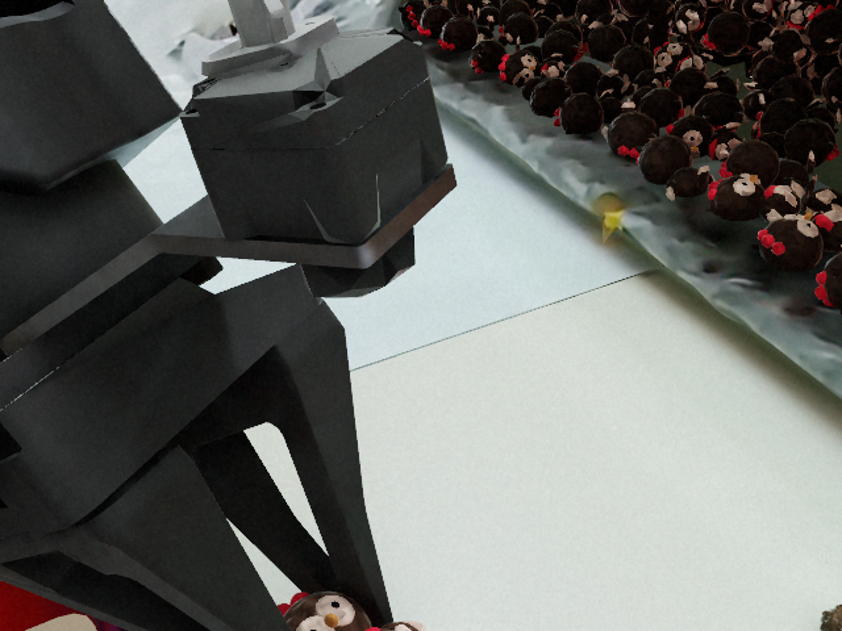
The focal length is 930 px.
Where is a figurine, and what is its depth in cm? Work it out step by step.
Position in the image: (657, 164)
Edges: (648, 142), (698, 195)
Apparent size = sqrt((698 - 648)**2 + (195 - 142)**2) = 73 px
Real size ~ 3.3 cm
Depth = focal length * real size / apparent size = 930 * 3.3 / 73 = 42.0 cm
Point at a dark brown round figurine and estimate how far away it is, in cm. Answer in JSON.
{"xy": [463, 30], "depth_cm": 54.8}
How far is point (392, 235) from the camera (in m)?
0.122
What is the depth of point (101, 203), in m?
0.173
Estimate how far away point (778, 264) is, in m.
0.352
